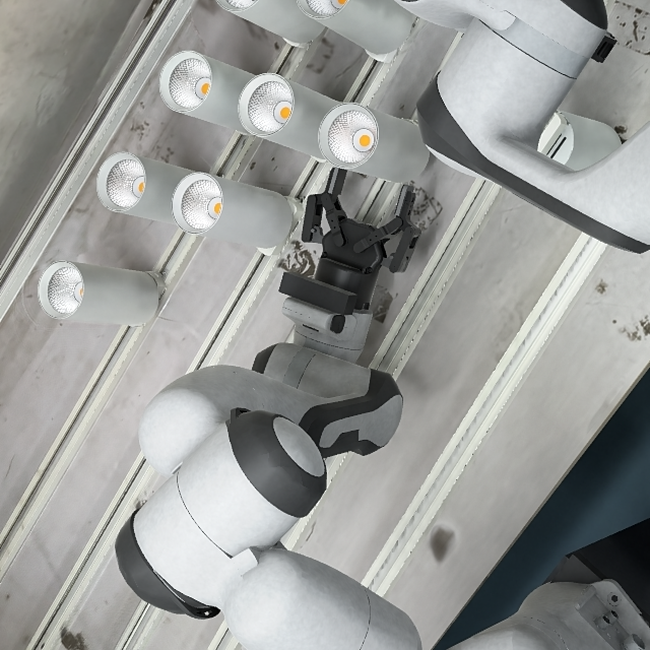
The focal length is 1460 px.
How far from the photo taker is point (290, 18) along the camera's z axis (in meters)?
1.788

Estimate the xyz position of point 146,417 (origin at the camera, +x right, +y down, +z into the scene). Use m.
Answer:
(-0.169, 0.088, 1.389)

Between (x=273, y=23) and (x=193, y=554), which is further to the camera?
(x=273, y=23)

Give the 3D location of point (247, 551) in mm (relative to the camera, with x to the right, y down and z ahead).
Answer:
(-69, 202, 1301)

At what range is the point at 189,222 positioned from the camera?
5.858 feet

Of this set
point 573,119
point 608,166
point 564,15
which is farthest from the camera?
point 573,119

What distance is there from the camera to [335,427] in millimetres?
1555

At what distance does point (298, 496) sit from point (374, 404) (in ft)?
1.183

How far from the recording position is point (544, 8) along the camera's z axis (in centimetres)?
111.3

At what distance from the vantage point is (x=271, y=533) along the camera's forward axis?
1.307 m

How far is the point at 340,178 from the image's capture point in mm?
1782

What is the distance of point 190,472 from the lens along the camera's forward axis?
51.84 inches

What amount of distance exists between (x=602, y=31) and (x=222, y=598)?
0.591m

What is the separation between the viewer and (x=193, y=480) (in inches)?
51.48

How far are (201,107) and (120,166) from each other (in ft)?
0.493

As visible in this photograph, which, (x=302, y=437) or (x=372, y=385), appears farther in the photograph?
(x=372, y=385)

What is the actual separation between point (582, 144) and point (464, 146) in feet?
1.586
